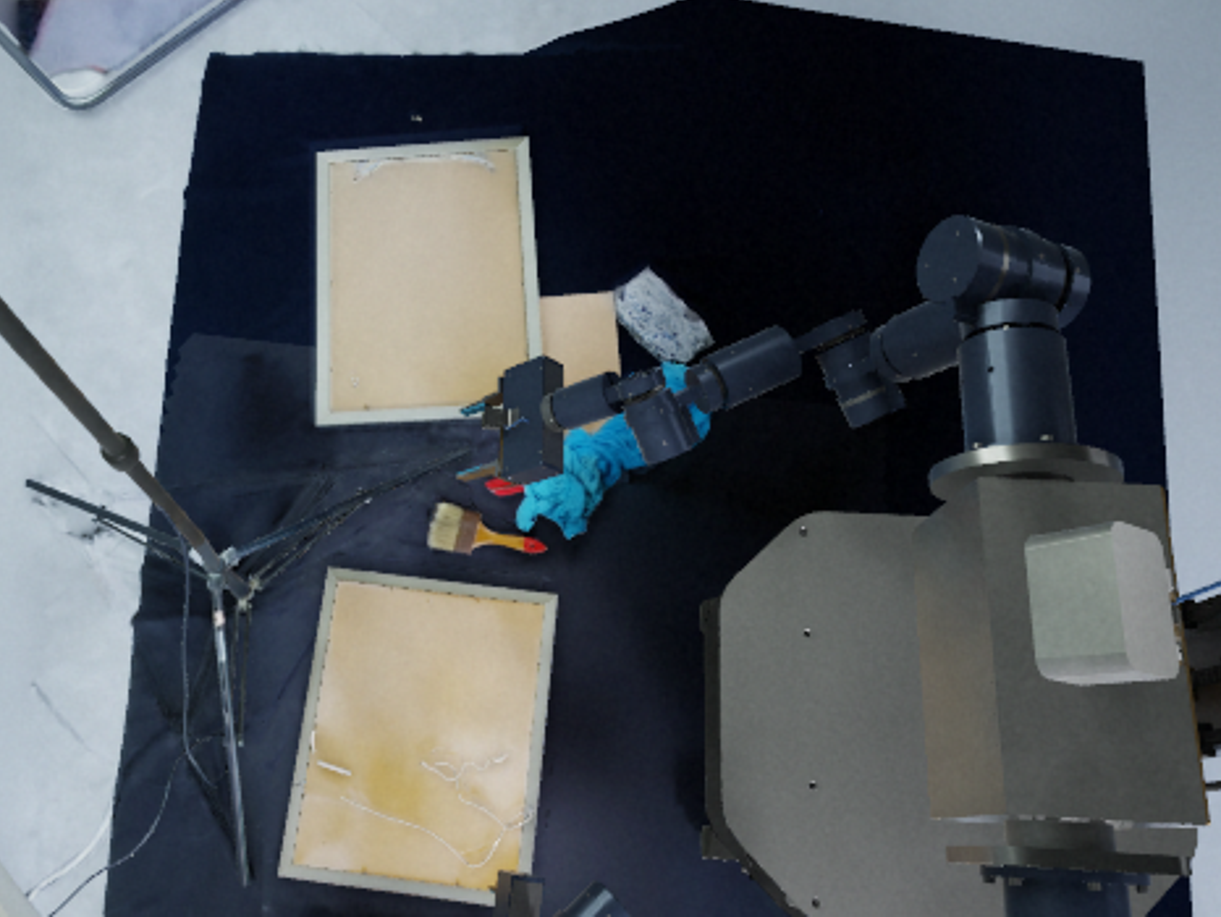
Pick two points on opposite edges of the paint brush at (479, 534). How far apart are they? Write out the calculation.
Real size ≈ 20.1 cm
Edge pixels: (430, 522), (544, 551)
Apparent size = √((544 - 430)² + (551 - 522)²) = 118 px
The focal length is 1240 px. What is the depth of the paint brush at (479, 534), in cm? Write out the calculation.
Depth = focal length · real size / apparent size = 1240 · 20.1 / 118 = 211.2 cm
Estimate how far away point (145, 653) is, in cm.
207.7
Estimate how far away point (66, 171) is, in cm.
240.6
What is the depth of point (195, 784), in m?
2.000
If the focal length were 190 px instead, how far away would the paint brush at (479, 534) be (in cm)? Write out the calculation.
Depth = focal length · real size / apparent size = 190 · 20.1 / 118 = 32.4 cm
